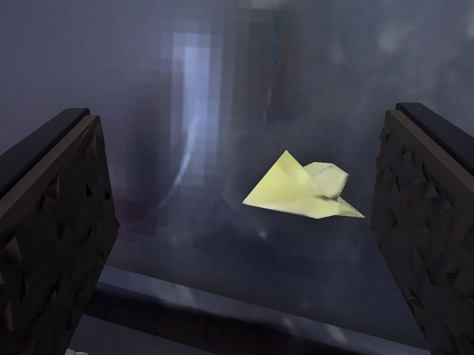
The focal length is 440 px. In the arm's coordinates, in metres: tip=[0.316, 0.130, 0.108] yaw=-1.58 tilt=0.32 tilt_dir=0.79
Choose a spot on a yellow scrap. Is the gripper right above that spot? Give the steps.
Yellow scrap: pixel (289, 184)
Spot straight below the gripper: (270, 149)
Offset right in the image ≈ 0.005 m
Offset up in the image ≈ -0.008 m
Image right, in the arm's axes = (cos(yaw), sin(yaw)) = (cos(-1.58), sin(-1.58)) = (-0.009, -1.000)
Image up, in the arm's axes = (-sin(yaw), cos(yaw)) = (1.000, -0.009)
Move = offset right × image right + offset up × image up = 0.005 × (-0.009, -1.000) + (-0.008) × (1.000, -0.009) = (-0.008, -0.005) m
Goal = tip + move = (0.316, 0.130) + (-0.008, -0.005) = (0.308, 0.125) m
Length of the move = √((-0.008)² + (-0.005)²) = 0.009 m
Lined up (within 0.02 m)? 0.009 < 0.02, so yes
